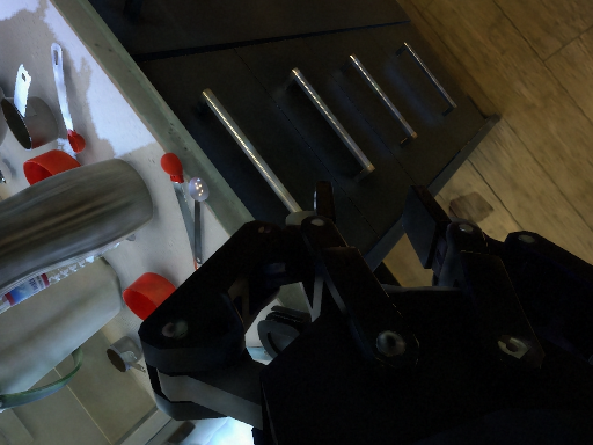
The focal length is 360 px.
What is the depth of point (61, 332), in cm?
48.2
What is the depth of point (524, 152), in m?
0.95
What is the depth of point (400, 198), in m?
0.53
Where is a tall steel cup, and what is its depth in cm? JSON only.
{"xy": [108, 198], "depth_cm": 33.0}
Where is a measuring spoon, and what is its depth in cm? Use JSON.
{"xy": [58, 71], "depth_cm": 35.4}
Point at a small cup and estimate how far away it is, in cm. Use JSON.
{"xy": [125, 347], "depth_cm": 64.0}
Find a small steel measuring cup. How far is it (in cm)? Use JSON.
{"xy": [33, 112], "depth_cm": 40.1}
